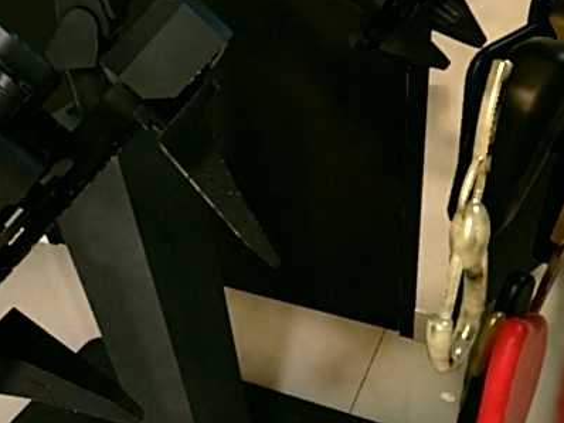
(1) Which one is more in the foreground, pixel <88, 72> or the keys located at <512, 163>?
Options: the keys located at <512, 163> | pixel <88, 72>
Solution: the keys located at <512, 163>
(2) Which object has the greater depth, pixel <311, 290> or pixel <169, 190>?
Options: pixel <311, 290> | pixel <169, 190>
Solution: pixel <311, 290>
(3) How far back from the lens is pixel <272, 17>?
Options: 1089 millimeters | 561 millimeters | 289 millimeters | 149 millimeters
Solution: 1089 millimeters
(4) Give me the depth of pixel <462, 126>.
Options: 164 millimeters | 80 millimeters | 336 millimeters
Solution: 164 millimeters
(5) I need to know: is pixel <457, 60> nearer the camera than pixel <112, 280> is?
Options: Yes | No
Solution: No
